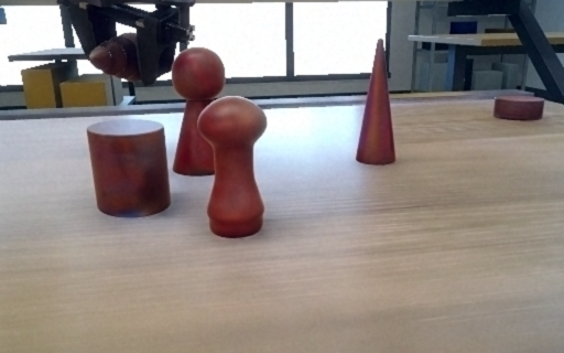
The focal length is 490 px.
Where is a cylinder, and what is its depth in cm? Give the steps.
Pixel: (139, 178)
Opposite edges: (92, 171), (167, 164)
Apparent size = sqrt((167 - 92)^2 + (171 - 164)^2) = 75 px
Real size: about 3.5 cm
Depth = focal length * real size / apparent size = 490 * 3.5 / 75 = 22.9 cm
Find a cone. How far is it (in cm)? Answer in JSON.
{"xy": [376, 131], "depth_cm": 29.9}
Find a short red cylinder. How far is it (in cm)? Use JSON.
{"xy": [518, 106], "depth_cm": 42.5}
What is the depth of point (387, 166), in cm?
30.2
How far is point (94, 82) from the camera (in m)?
1.71
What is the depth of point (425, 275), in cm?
17.1
